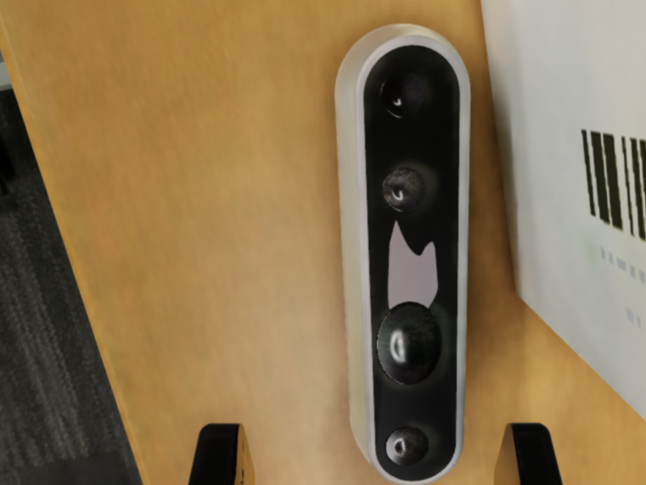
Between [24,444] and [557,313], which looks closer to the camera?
[557,313]

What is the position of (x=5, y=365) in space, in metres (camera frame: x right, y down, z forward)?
(-0.552, 0.216, 1.167)

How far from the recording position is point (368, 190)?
0.11m

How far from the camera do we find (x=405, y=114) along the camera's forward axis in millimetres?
109

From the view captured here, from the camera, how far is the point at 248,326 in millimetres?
145

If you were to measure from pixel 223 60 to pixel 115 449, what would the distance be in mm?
1215

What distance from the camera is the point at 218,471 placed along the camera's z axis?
10.6cm

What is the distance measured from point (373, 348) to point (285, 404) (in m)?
0.04

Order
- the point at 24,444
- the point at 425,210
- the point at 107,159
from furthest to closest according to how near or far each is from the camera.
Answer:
the point at 24,444, the point at 107,159, the point at 425,210

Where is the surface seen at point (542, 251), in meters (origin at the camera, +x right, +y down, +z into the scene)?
(0.041, 0.002, 0.120)

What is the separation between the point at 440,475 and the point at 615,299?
0.183ft

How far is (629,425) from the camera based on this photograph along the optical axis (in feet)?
0.51

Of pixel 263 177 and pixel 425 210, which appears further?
pixel 263 177

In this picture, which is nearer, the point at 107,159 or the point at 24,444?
the point at 107,159

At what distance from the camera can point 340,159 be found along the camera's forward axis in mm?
120

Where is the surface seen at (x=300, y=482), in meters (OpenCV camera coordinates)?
(-0.005, 0.058, 0.155)

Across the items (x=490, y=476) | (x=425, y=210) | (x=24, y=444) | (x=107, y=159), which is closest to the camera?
(x=425, y=210)

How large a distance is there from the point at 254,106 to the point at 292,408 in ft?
0.22

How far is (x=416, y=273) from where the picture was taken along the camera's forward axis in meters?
0.12

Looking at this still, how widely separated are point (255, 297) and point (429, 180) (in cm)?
5.1

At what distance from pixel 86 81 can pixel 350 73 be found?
54 mm

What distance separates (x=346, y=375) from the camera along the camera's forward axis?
0.489 ft

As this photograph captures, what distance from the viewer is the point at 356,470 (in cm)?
15.5
